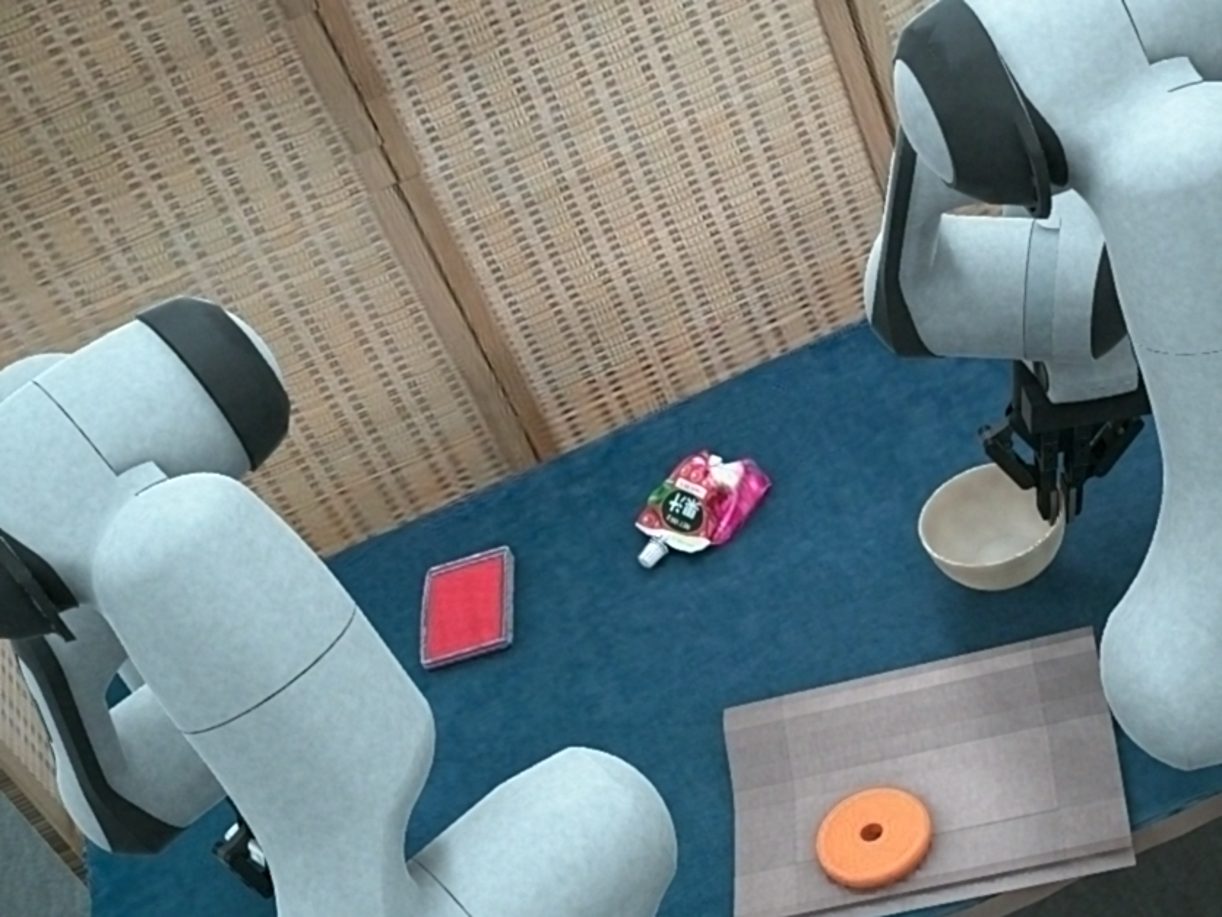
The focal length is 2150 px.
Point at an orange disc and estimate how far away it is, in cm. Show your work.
Location: (871, 809)
Edges: (818, 856), (929, 819)
Span in pixels = sqrt((929 - 818)^2 + (856 - 819)^2) = 117 px
Physical span ≈ 8.6 cm
Distance = focal length * physical span / span in pixels = 2150 * 8.6 / 117 = 158.0 cm
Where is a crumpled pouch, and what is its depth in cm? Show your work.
Location: (676, 512)
Edges: (660, 548), (746, 457)
Span in pixels = sqrt((746 - 660)^2 + (548 - 457)^2) = 125 px
Physical span ≈ 11.1 cm
Distance = focal length * physical span / span in pixels = 2150 * 11.1 / 125 = 190.9 cm
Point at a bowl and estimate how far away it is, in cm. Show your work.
Location: (977, 550)
Edges: (923, 507), (1058, 548)
Span in pixels = sqrt((1058 - 923)^2 + (548 - 507)^2) = 141 px
Physical span ≈ 11.7 cm
Distance = focal length * physical span / span in pixels = 2150 * 11.7 / 141 = 178.4 cm
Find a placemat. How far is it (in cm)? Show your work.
Location: (1003, 753)
Edges: (735, 821), (1116, 745)
Span in pixels = sqrt((1116 - 735)^2 + (821 - 745)^2) = 389 px
Physical span ≈ 29.6 cm
Distance = focal length * physical span / span in pixels = 2150 * 29.6 / 389 = 163.6 cm
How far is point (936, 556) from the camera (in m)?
1.680
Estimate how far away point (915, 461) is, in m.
1.898
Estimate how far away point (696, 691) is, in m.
1.782
